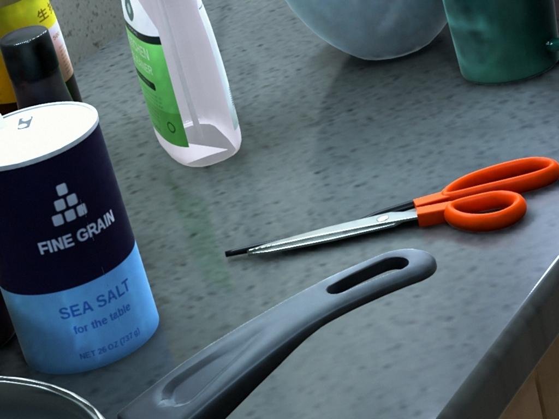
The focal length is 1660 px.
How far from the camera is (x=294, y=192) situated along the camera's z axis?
1133 millimetres

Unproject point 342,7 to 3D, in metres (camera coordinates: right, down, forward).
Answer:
(0.047, -0.153, 1.259)

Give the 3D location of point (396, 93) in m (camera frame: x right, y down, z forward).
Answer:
(0.088, -0.087, 1.250)

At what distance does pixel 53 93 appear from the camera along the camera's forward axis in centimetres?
105.1

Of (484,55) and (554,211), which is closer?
(554,211)

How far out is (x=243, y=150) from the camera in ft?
4.008

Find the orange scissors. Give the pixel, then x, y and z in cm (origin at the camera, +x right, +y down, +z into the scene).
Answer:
(527, 172), at (15.9, -2.4, 106.7)

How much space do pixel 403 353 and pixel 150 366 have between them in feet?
0.501

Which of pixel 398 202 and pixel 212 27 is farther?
pixel 212 27

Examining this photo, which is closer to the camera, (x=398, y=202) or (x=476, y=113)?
(x=398, y=202)

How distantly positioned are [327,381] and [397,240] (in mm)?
158

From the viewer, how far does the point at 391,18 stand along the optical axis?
49.74 inches

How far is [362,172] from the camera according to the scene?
113.6 cm

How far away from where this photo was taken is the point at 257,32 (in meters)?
1.454

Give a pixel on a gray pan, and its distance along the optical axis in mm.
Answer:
(267, 335), 657 mm

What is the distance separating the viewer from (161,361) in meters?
0.965

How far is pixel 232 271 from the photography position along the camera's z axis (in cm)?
104.8

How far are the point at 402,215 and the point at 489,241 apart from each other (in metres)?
0.068

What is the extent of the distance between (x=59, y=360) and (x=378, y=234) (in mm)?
217
